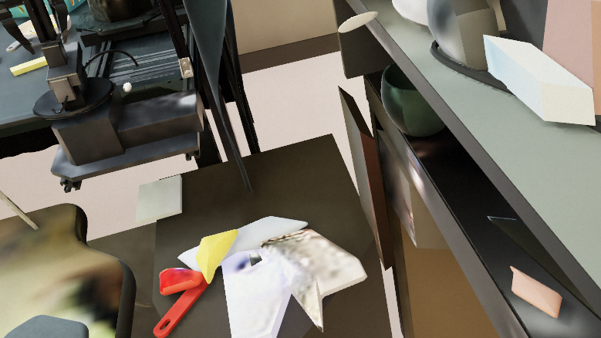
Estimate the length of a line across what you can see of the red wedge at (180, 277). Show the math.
Real size ≈ 7.2 cm
Edges: (159, 283), (200, 272)
Size in the image = √((200 - 159)² + (283 - 272)²) = 42 px
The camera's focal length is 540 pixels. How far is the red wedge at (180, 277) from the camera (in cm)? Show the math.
Depth = focal length × real size / size in the image = 540 × 7.2 / 42 = 92.6 cm
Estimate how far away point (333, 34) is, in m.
2.710
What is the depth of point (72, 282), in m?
0.924
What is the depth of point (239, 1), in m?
2.498
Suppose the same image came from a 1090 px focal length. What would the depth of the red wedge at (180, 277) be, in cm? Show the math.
Depth = focal length × real size / size in the image = 1090 × 7.2 / 42 = 186.9 cm
